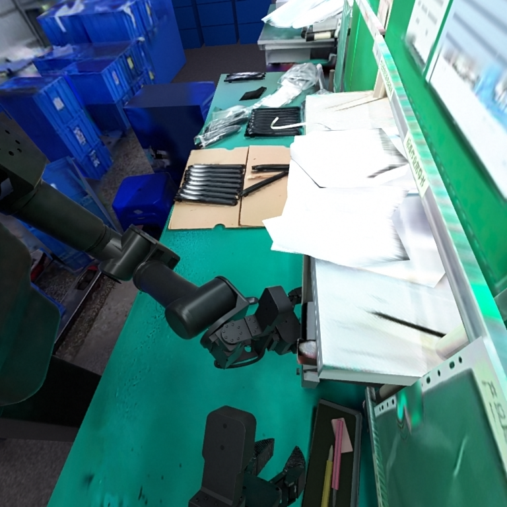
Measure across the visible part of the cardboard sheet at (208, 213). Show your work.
Physical size ≈ 25.3 cm
Edge pixels: (171, 215), (240, 212)
Size in the image = √((240 − 171)² + (215 − 212)²) = 69 px
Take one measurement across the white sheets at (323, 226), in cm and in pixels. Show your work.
Physical size ≈ 18.3 cm
Edge pixels: (265, 226), (394, 226)
Size in the image = 394 − 265 = 129 px
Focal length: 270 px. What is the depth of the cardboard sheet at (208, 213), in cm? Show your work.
Depth = focal length × physical size ÷ size in the image = 270 × 25.3 ÷ 69 = 99.0 cm
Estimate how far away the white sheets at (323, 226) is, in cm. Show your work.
Depth = focal length × physical size ÷ size in the image = 270 × 18.3 ÷ 129 = 38.3 cm
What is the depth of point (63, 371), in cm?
70.8
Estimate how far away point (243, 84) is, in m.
1.598
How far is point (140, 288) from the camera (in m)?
0.608
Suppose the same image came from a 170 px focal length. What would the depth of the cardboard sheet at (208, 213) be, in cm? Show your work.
Depth = focal length × physical size ÷ size in the image = 170 × 25.3 ÷ 69 = 62.3 cm
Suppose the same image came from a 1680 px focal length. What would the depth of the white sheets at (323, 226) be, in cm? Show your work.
Depth = focal length × physical size ÷ size in the image = 1680 × 18.3 ÷ 129 = 238.3 cm
